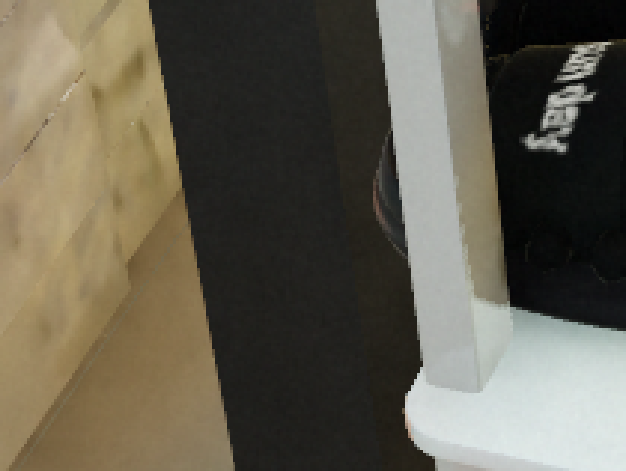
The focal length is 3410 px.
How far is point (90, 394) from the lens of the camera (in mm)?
2530

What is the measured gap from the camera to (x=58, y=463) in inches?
97.59

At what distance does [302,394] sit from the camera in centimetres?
224.5

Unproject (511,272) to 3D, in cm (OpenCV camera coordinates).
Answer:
(7.2, 1.4, 123.8)

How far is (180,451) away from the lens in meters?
2.47

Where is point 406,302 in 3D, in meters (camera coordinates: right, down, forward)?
(0.062, 0.044, 2.243)

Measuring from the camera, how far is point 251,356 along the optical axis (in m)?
2.24

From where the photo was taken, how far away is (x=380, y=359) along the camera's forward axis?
2.22 m

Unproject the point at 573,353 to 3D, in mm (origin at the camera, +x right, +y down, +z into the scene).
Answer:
(94, 42, 1228)

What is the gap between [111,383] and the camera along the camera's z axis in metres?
2.54

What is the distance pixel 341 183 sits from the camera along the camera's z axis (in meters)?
2.10

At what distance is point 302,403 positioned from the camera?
2250mm
